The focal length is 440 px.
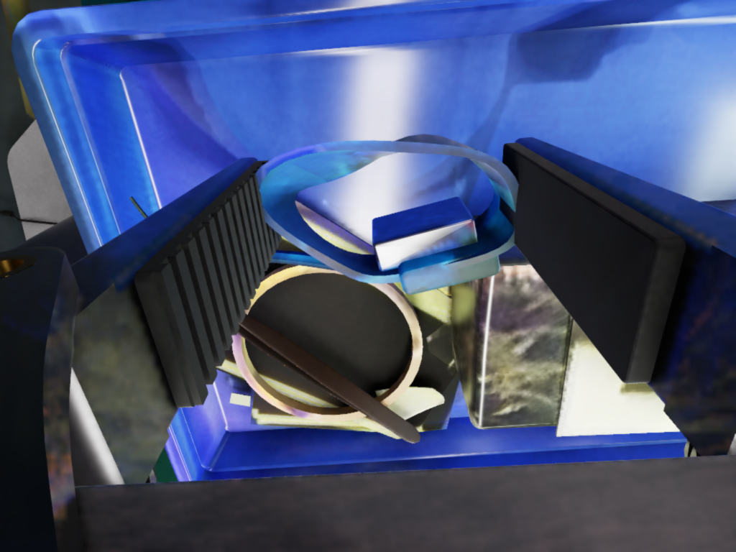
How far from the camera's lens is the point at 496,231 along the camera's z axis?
0.352ft

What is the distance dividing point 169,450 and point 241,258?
16.2 cm

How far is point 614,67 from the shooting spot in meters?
0.162

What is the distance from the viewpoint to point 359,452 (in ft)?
0.745

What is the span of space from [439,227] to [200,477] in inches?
7.39

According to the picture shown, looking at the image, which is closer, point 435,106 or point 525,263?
point 525,263

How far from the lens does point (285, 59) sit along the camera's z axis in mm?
159

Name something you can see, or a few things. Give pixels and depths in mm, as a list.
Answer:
- cream-yellow ring [324,412]: 216 mm
- dark tweezers [323,379]: 194 mm

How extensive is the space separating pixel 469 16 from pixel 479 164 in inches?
2.58

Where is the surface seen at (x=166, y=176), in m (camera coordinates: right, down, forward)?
(-0.081, -0.040, 0.178)

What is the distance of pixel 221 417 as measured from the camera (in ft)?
0.766

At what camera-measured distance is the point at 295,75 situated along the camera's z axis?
162mm

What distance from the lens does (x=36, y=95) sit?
0.135 m

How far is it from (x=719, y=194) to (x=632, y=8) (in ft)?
0.294

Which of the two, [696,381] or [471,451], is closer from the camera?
[696,381]

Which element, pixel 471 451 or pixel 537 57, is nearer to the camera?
pixel 537 57

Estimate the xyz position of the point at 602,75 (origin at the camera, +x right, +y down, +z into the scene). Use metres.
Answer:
(0.087, -0.074, 0.163)

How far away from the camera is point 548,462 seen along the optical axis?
218 millimetres
